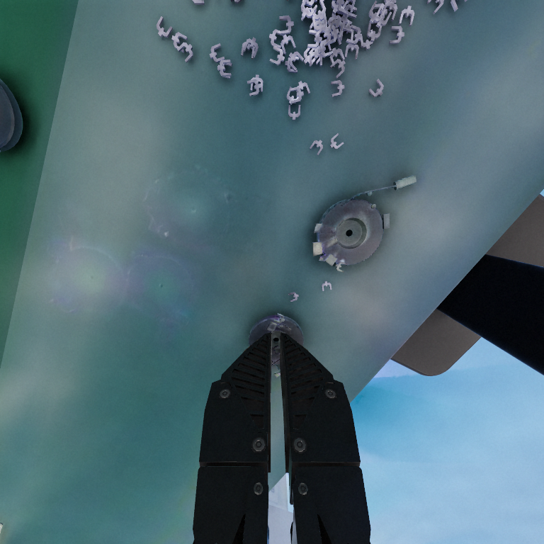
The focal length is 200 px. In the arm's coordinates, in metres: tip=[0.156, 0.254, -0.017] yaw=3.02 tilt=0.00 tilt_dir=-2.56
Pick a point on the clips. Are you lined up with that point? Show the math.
Clips: pixel (332, 23)
Where the gripper would land: (275, 335)
Error right in the image ≈ 0.028 m
Error up in the image ≈ 0.184 m
Image right, in the arm's axes = (cos(yaw), sin(yaw)) = (cos(3.02), sin(3.02)) = (-0.993, 0.121)
Image up, in the arm's axes = (-sin(yaw), cos(yaw)) = (-0.121, -0.993)
Move = error right × image right + error up × image up = 0.028 × (-0.993, 0.121) + 0.184 × (-0.121, -0.993) = (-0.050, -0.179) m
Goal = tip + move = (0.156, 0.254) + (-0.050, -0.179) = (0.106, 0.075) m
Length of the move = √((-0.050)² + (-0.179)²) = 0.186 m
Lined up (within 0.02 m)? 0.186 ≥ 0.02, so no
